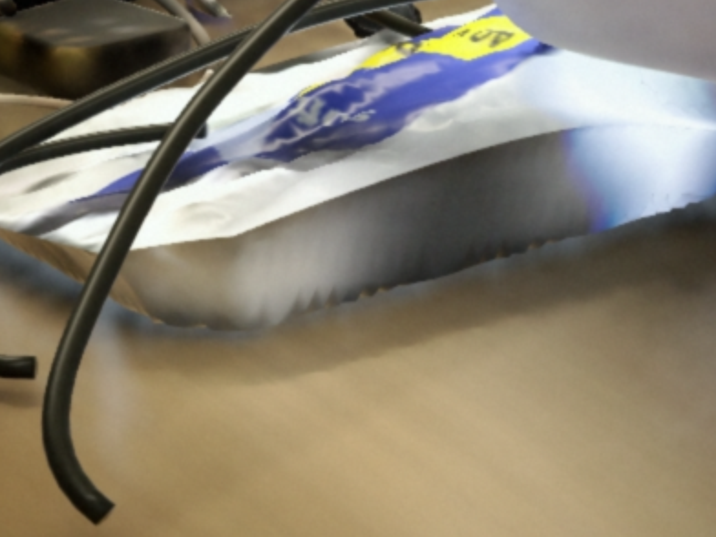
### Could you estimate how far the spot at pixel <501, 108> is from the camera? (in centimetres)
100.4

### What is the depth value of the spot at pixel <271, 463>? (in centimetres)
88.0

### Which is the far one, the spot at pixel <252, 468> or the spot at pixel <514, 53>?
spot at pixel <514, 53>

### Range to the spot at pixel <293, 97>? (in centimetres)
106.4

### What is the depth value of the spot at pixel <505, 15>? (in centimetres)
101.9

